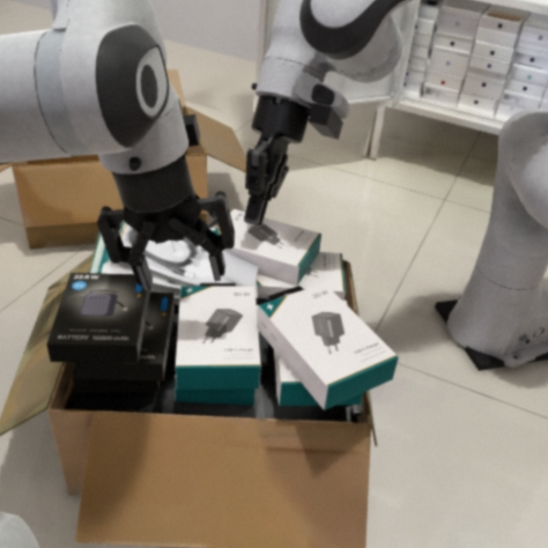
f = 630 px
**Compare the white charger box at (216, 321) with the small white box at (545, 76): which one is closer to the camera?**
The white charger box is the nearer one.

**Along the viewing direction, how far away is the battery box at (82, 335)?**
The battery box at (82, 335) sits about 712 millimetres away.

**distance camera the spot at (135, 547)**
Somewhere near 783 millimetres.

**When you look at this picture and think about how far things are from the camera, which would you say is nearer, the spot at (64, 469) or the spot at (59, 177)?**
Going with the spot at (64, 469).

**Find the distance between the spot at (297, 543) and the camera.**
Approximately 718 millimetres.

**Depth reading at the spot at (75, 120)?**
I'd say 468 millimetres.

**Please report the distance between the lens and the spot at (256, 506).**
The camera is 723 millimetres from the spot at (256, 506).

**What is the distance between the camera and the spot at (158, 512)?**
About 712 millimetres from the camera.

